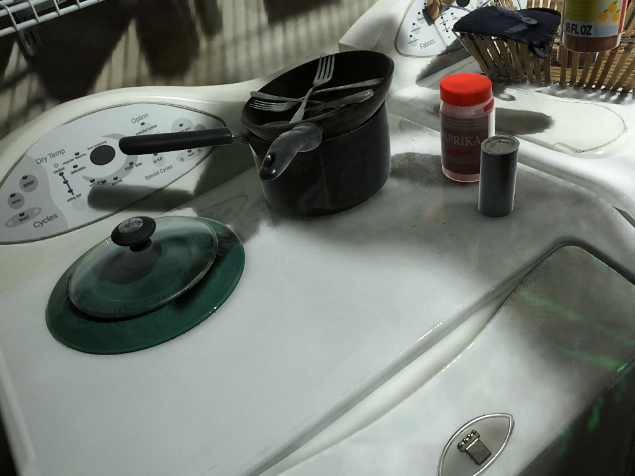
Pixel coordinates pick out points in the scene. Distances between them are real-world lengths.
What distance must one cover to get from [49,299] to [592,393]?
0.617 m

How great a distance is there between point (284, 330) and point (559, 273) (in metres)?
0.305

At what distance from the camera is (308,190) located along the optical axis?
2.341 ft

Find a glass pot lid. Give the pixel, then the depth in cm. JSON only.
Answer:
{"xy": [110, 275], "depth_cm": 65.2}

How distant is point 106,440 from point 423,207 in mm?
444

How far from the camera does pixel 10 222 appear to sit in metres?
0.729

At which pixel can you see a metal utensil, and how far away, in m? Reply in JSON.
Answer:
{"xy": [290, 105], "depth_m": 0.752}

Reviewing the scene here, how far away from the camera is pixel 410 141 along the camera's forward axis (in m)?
0.859

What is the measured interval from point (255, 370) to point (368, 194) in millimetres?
289

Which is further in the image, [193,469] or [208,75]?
[208,75]

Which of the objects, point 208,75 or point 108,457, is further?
point 208,75

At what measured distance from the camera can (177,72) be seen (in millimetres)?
1121

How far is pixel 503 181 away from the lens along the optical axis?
645 millimetres

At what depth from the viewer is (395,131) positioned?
891 mm

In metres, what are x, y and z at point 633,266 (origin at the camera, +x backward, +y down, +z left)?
(-0.642, 0.033, -0.357)

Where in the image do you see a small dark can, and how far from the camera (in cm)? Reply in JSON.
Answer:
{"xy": [501, 179], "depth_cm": 64.3}

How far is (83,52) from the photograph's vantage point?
1.001m

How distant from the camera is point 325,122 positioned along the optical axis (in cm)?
64.5

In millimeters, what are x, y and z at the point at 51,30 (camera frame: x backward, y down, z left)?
(-955, -350, 448)

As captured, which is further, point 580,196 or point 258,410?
point 580,196
